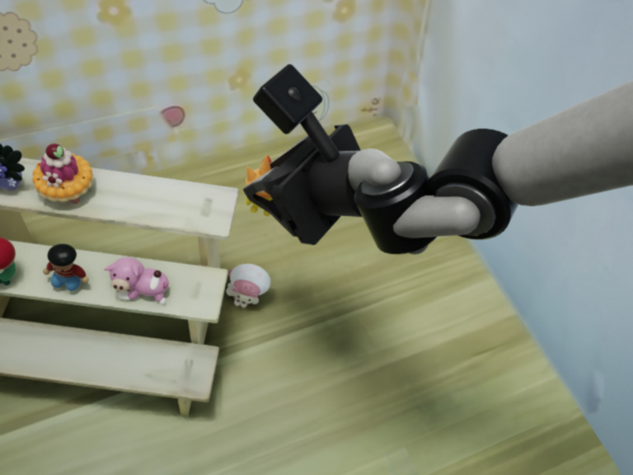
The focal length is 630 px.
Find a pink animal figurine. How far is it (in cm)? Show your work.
Pixel: (140, 282)
Edges: (109, 276), (168, 284)
Span in the image = √((168 - 109)² + (284 - 276)²) = 60 px
Real span ≈ 5.9 cm
Depth = focal length · real span / span in the image = 630 · 5.9 / 60 = 62.0 cm
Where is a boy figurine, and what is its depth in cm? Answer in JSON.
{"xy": [68, 275], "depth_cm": 63.6}
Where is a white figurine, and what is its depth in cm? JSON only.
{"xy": [242, 277], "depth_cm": 75.6}
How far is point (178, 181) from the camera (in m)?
0.674
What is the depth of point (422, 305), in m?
0.810
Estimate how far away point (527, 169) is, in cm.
40.1
